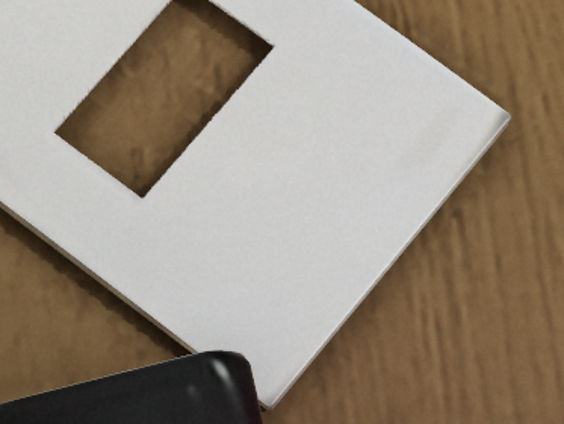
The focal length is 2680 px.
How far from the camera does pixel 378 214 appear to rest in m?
0.571

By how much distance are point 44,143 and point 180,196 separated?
0.105 feet

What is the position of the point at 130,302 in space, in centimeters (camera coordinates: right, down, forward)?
(-3.2, 1.9, 56.5)

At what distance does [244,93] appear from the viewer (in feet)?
1.903

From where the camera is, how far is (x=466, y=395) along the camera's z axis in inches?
22.08

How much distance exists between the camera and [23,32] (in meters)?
0.588

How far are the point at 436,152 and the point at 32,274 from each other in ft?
0.296

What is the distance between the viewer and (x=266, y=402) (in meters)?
0.557

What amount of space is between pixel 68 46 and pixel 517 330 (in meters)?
0.116

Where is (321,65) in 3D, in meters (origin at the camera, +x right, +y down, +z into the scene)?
(0.009, -0.032, 0.582)

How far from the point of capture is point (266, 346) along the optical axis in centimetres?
56.1

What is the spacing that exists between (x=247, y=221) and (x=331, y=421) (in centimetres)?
4.6

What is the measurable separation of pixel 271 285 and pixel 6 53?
7.9 cm

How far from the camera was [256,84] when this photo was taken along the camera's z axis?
58.1 centimetres

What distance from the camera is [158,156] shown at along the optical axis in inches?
22.96

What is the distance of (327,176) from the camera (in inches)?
22.58

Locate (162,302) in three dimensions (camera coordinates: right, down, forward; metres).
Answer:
(-0.025, 0.019, 0.564)
